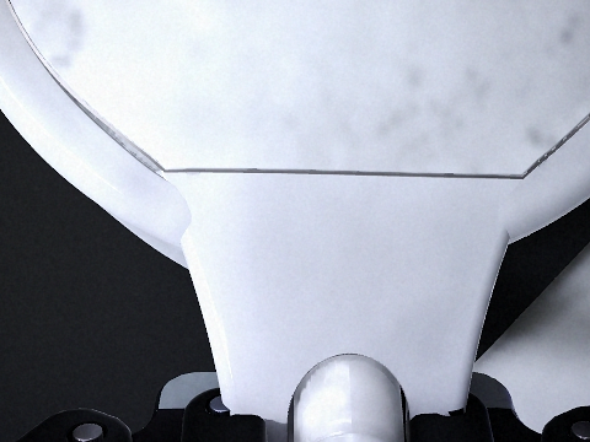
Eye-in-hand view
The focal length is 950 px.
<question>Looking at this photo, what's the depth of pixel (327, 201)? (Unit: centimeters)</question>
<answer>Its depth is about 13.2 cm.</answer>
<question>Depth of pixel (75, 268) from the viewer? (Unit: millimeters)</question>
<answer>I'd say 319 mm.</answer>
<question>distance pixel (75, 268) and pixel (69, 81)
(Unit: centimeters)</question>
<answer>Just about 19.3 cm.</answer>
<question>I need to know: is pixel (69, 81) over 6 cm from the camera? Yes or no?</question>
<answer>yes</answer>
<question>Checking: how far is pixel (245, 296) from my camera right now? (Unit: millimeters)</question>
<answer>Close to 132 mm.</answer>
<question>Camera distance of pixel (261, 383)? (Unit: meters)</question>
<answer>Roughly 0.133 m.</answer>
